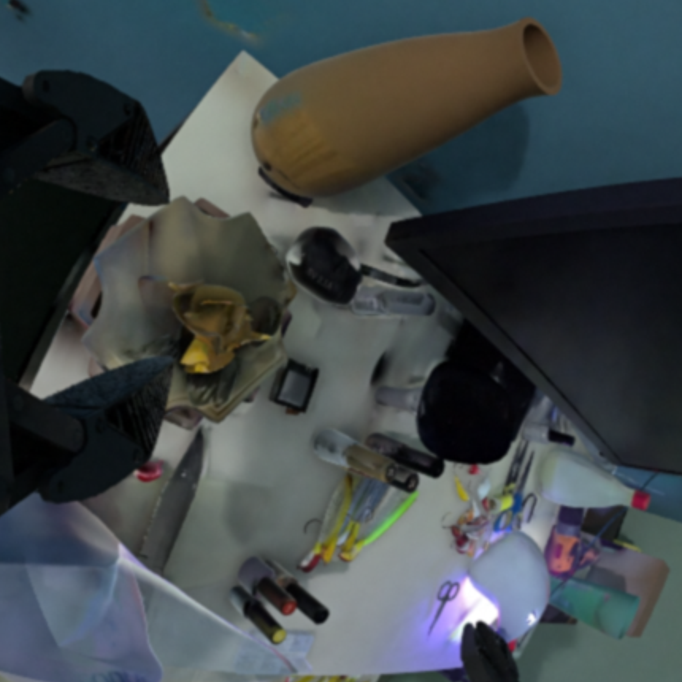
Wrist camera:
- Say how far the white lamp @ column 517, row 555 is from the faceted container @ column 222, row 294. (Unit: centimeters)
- 59.1 centimeters
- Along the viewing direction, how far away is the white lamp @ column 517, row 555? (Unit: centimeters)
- 61.7 centimeters
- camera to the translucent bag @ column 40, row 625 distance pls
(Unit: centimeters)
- 13.5 centimeters
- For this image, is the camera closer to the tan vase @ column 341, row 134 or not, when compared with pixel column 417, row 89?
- no
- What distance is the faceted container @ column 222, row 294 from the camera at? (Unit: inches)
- 9.8 inches
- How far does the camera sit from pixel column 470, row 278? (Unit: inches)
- 13.6 inches
